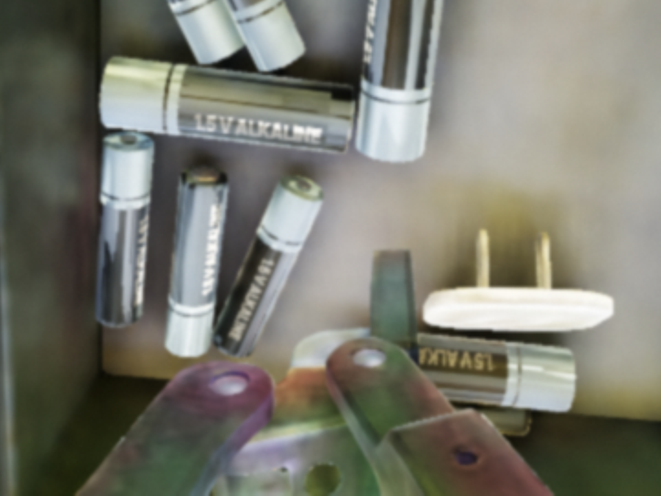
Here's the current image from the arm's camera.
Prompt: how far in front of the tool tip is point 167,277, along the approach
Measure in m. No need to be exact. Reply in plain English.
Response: Still 0.03 meters.

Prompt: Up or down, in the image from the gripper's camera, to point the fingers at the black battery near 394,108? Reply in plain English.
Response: Direction: up.

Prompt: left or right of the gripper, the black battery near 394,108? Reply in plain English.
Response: The answer is left.

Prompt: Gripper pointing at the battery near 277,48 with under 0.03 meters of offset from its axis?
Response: no

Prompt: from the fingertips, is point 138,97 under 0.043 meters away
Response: no

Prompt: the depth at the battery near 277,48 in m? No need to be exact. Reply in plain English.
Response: About 0.18 meters.

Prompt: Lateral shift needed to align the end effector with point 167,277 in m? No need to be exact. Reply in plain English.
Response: For point 167,277: 0.08 meters left.

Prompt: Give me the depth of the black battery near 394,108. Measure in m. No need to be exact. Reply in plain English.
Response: Somewhere near 0.18 meters.

